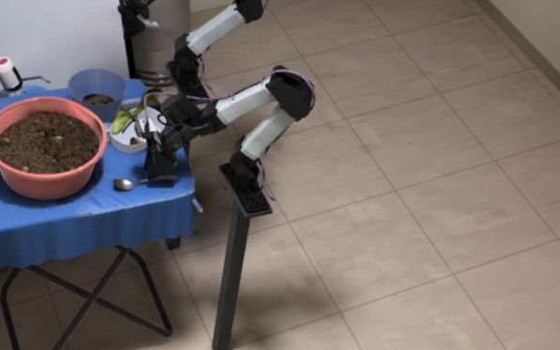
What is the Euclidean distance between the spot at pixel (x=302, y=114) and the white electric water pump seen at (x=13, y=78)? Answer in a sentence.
The segment joining the spot at pixel (x=302, y=114) and the white electric water pump seen at (x=13, y=78) has a length of 116 cm.
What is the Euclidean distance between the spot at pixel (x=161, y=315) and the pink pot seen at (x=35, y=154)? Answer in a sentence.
The segment joining the spot at pixel (x=161, y=315) and the pink pot seen at (x=35, y=154) has a length of 92 cm.
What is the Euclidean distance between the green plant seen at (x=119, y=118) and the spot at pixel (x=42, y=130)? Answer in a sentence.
The segment joining the green plant seen at (x=119, y=118) and the spot at pixel (x=42, y=130) has a length of 22 cm.
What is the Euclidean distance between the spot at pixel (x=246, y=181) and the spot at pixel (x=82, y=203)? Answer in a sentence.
The segment joining the spot at pixel (x=246, y=181) and the spot at pixel (x=82, y=203) has a length of 45 cm.
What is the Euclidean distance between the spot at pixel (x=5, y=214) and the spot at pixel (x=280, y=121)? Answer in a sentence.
The segment joining the spot at pixel (x=5, y=214) and the spot at pixel (x=280, y=121) has a length of 76 cm.
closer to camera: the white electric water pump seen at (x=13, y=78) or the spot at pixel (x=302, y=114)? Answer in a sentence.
Of the spot at pixel (x=302, y=114) and the white electric water pump seen at (x=13, y=78), the one nearer the lens is the spot at pixel (x=302, y=114).
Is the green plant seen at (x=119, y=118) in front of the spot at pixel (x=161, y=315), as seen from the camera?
yes
